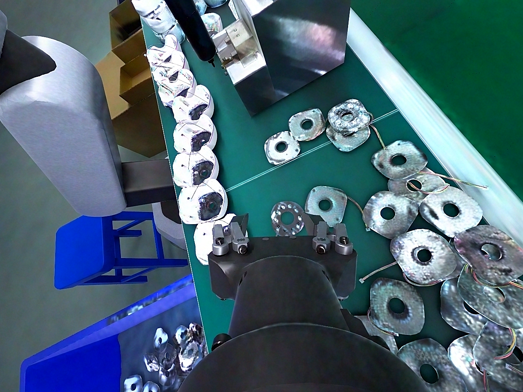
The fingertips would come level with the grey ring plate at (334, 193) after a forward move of 6 cm.
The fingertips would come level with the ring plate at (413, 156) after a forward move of 5 cm.
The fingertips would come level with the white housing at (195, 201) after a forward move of 12 cm.
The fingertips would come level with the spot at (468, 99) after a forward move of 8 cm.
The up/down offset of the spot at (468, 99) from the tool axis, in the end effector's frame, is 15 cm up.
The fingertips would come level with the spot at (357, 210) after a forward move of 5 cm.
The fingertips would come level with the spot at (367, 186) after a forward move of 6 cm.
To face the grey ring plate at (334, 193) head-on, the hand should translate 9 cm right and 1 cm up.
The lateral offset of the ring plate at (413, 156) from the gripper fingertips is 19 cm right.
